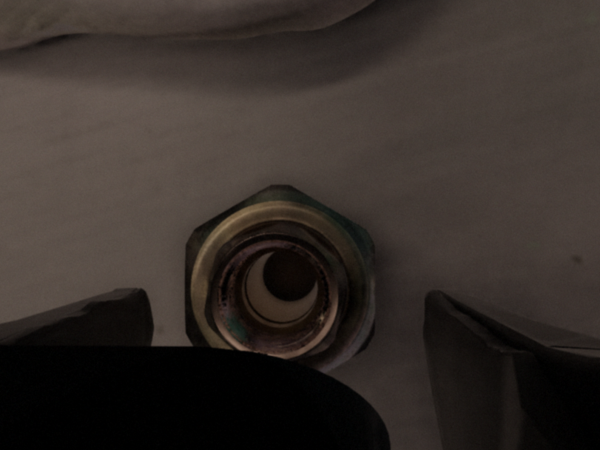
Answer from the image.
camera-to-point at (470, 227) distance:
18.7 centimeters
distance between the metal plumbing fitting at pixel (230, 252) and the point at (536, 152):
9.2 centimeters
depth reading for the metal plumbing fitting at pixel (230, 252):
13.7 centimeters
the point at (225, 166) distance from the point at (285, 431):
17.1 centimeters
